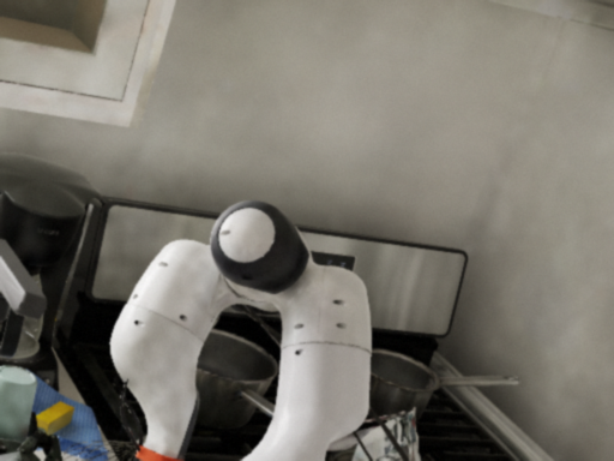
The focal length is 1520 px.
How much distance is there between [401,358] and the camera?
2.768 m

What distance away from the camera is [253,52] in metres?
2.697

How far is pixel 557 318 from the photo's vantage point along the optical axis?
2821 millimetres

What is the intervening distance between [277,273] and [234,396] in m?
0.629

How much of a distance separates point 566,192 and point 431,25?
40.1cm

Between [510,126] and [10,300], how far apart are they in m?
1.438

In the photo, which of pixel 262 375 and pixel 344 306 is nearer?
pixel 344 306

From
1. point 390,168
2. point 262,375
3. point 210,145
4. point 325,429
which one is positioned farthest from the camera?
point 390,168

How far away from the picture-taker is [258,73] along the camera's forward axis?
2718 millimetres

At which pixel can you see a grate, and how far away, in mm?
[444, 396], 2873 mm

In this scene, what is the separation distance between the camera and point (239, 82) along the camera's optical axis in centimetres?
270.9

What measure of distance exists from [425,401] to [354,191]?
45.9 cm

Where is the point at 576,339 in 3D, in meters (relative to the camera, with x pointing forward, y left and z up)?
(2.766, -0.489, -0.197)

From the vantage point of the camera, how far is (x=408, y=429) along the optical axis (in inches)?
94.12

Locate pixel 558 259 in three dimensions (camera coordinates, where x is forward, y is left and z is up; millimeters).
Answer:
(2842, -469, -55)

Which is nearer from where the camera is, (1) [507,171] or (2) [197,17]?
(2) [197,17]

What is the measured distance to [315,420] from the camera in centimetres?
177.2

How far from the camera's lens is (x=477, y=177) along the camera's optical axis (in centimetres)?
302.4
